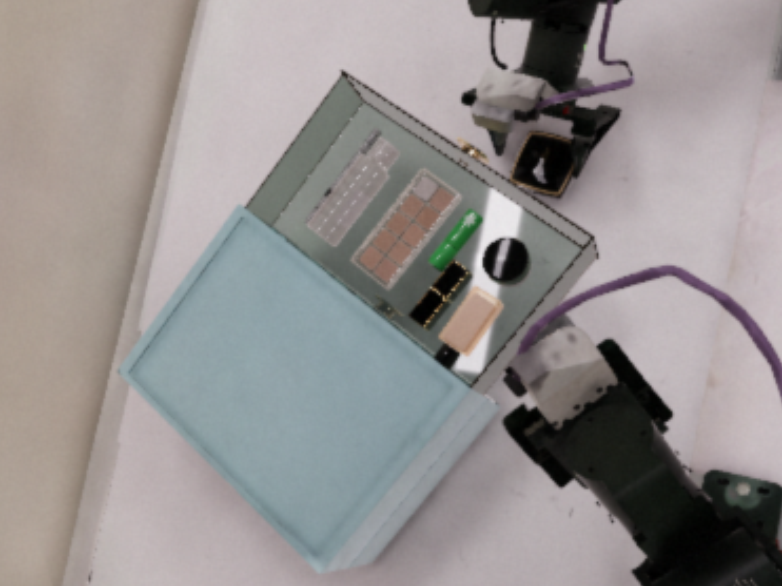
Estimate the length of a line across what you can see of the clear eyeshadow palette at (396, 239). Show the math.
Actual span ≈ 12.5 cm
Opposite edges: (368, 274), (443, 181)
Apparent span = √((443 − 368)² + (274 − 181)²) = 119 px
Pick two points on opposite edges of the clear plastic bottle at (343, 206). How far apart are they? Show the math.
Actual span ≈ 10.0 cm
Opposite edges: (321, 236), (378, 160)
Apparent span = √((378 − 321)² + (236 − 160)²) = 95 px
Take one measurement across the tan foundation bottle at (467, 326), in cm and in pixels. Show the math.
Actual span ≈ 6.3 cm
Opposite edges: (453, 347), (489, 295)
Apparent span = √((489 − 453)² + (347 − 295)²) = 63 px
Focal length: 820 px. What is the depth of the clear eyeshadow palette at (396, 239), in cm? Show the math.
Distance from the camera = focal length × actual span / apparent span = 820 × 12.5 / 119 = 86.1 cm
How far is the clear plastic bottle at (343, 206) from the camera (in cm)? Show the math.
Distance from the camera = focal length × actual span / apparent span = 820 × 10.0 / 95 = 86.3 cm
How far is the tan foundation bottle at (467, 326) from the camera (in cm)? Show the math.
Distance from the camera = focal length × actual span / apparent span = 820 × 6.3 / 63 = 82.0 cm
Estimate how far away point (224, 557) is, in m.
1.028
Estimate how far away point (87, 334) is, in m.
1.079
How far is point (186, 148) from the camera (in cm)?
112.5
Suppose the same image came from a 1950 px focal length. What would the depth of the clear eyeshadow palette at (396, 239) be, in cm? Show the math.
Distance from the camera = focal length × actual span / apparent span = 1950 × 12.5 / 119 = 204.8 cm
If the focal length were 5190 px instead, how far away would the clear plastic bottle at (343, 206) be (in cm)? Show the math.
Distance from the camera = focal length × actual span / apparent span = 5190 × 10.0 / 95 = 546.3 cm
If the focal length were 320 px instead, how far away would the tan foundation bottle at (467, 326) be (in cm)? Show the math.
Distance from the camera = focal length × actual span / apparent span = 320 × 6.3 / 63 = 32.0 cm
